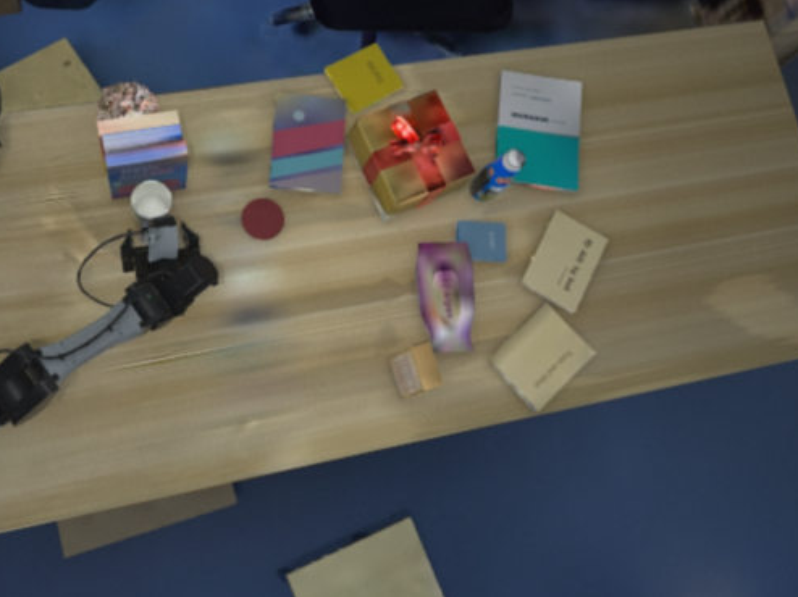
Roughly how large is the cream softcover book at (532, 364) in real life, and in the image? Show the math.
Physical size ≈ 18.5 cm
Edges: (510, 386), (571, 327)
Size in pixels = √((571 - 510)² + (386 - 327)²) = 85 px
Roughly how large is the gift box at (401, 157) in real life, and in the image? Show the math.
Physical size ≈ 22.1 cm
Edges: (361, 175), (457, 132)
Size in pixels = √((457 - 361)² + (175 - 132)²) = 105 px
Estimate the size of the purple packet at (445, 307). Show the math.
Physical size ≈ 22.7 cm
Edges: (442, 242), (448, 351)
Size in pixels = √((448 - 442)² + (351 - 242)²) = 109 px
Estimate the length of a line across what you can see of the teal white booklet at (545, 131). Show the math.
Physical size ≈ 19.6 cm
Edges: (496, 129), (579, 133)
Size in pixels = √((579 - 496)² + (133 - 129)²) = 83 px
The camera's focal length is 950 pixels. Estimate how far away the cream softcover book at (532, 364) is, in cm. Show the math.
Distance = focal length · physical size / size in pixels = 950 · 18.5 / 85 = 206.8 cm
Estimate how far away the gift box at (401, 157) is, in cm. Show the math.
Distance = focal length · physical size / size in pixels = 950 · 22.1 / 105 = 200.0 cm
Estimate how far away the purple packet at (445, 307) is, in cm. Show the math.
Distance = focal length · physical size / size in pixels = 950 · 22.7 / 109 = 197.8 cm
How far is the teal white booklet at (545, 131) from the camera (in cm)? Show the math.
Distance = focal length · physical size / size in pixels = 950 · 19.6 / 83 = 224.3 cm
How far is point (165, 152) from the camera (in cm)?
176.4
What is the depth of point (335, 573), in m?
2.086
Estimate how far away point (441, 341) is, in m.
1.935
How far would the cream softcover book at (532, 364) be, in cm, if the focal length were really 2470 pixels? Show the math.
Distance = focal length · physical size / size in pixels = 2470 · 18.5 / 85 = 537.6 cm
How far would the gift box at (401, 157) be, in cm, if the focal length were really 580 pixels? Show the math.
Distance = focal length · physical size / size in pixels = 580 · 22.1 / 105 = 122.1 cm
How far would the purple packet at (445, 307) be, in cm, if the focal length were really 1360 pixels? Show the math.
Distance = focal length · physical size / size in pixels = 1360 · 22.7 / 109 = 283.2 cm
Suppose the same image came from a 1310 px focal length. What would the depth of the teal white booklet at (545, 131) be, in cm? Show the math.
Distance = focal length · physical size / size in pixels = 1310 · 19.6 / 83 = 309.3 cm
